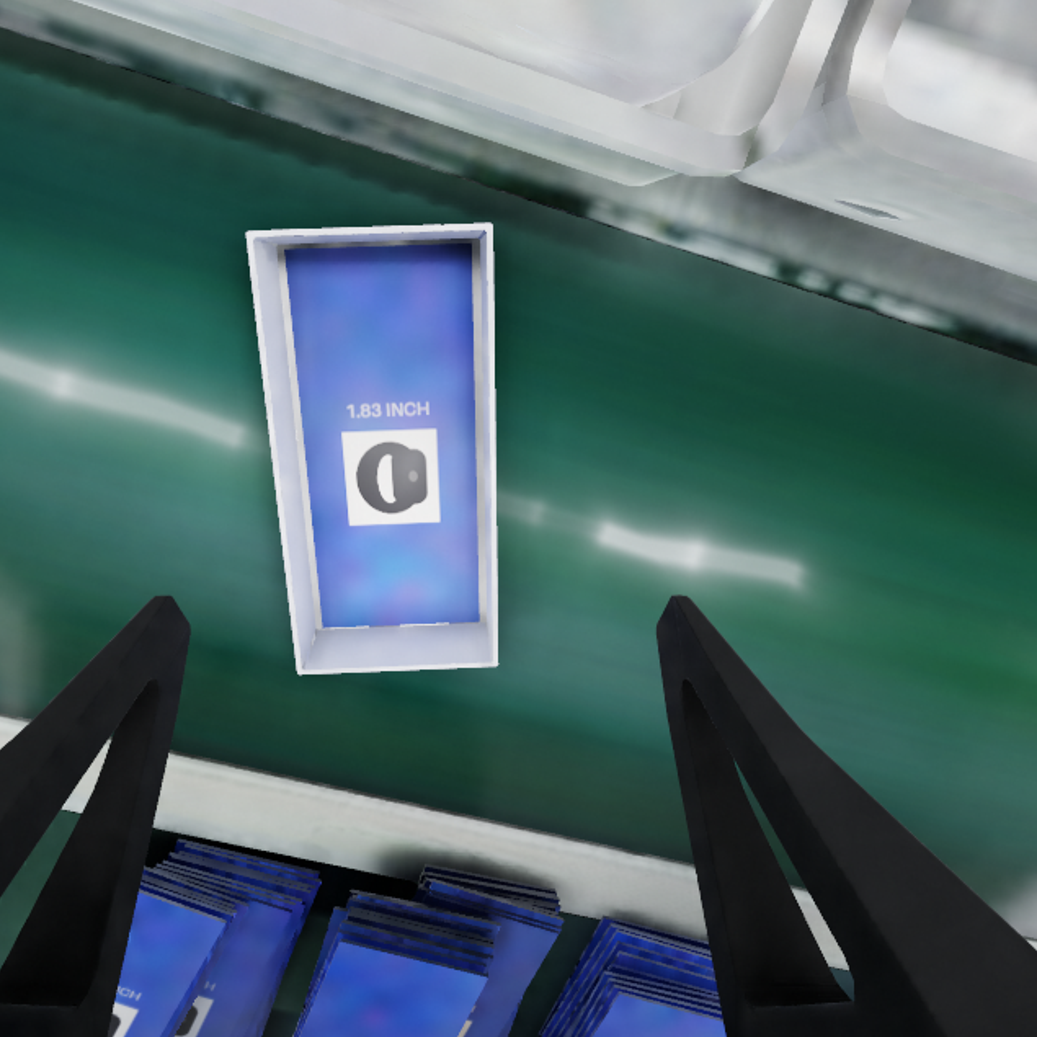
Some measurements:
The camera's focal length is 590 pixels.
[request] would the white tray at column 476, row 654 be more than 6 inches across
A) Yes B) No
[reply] B) No
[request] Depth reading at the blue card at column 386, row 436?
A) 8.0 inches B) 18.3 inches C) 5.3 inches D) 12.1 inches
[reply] A) 8.0 inches
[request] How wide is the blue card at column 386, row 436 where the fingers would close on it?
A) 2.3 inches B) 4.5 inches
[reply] A) 2.3 inches
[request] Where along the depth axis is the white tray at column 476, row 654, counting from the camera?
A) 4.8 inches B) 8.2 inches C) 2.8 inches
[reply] B) 8.2 inches
